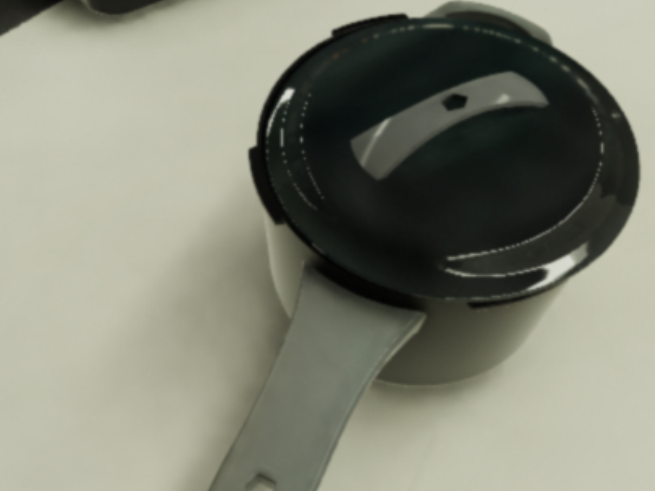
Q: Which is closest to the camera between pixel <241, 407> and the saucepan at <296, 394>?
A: The saucepan at <296, 394>
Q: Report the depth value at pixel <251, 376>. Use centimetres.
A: 27.5 cm
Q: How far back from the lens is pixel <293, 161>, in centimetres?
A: 21.9 cm
